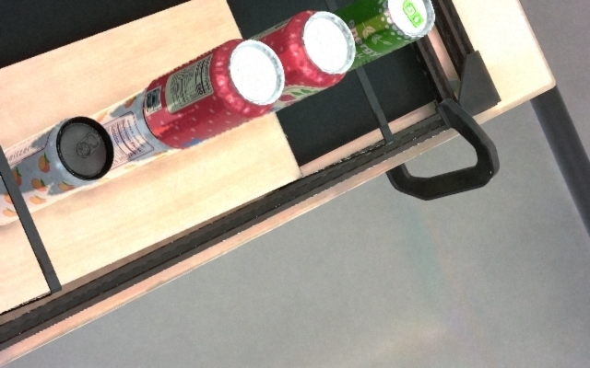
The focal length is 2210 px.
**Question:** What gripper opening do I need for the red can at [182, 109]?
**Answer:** ~0.07 metres.

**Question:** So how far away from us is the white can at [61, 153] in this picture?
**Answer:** ~1.78 metres.

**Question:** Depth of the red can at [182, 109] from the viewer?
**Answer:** ~1.78 metres.

